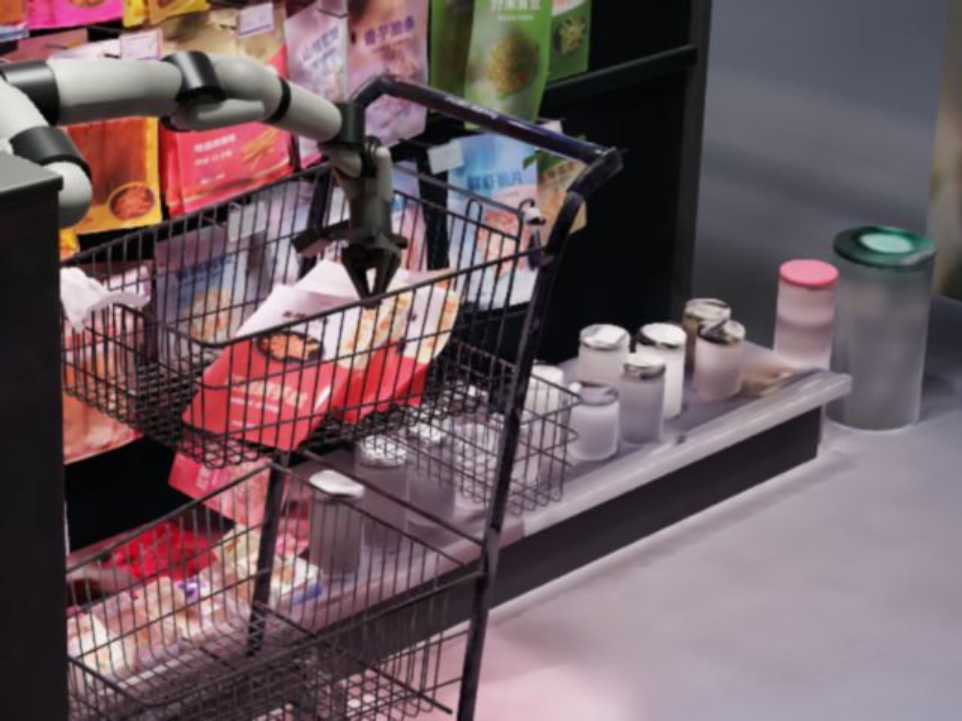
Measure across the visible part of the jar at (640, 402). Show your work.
Physical size: about 16.2 cm
Endpoints: (639, 444), (643, 353)
Size in pixels = sqrt((643 - 639)^2 + (444 - 353)^2) = 91 px
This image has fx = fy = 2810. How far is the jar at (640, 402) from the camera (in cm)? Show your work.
Distance from the camera = focal length * physical size / size in pixels = 2810 * 16.2 / 91 = 500.2 cm
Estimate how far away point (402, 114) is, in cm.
445.0
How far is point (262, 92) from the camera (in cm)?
345.1
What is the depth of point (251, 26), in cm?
403.5
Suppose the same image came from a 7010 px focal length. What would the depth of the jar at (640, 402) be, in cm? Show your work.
Distance from the camera = focal length * physical size / size in pixels = 7010 * 16.2 / 91 = 1247.9 cm
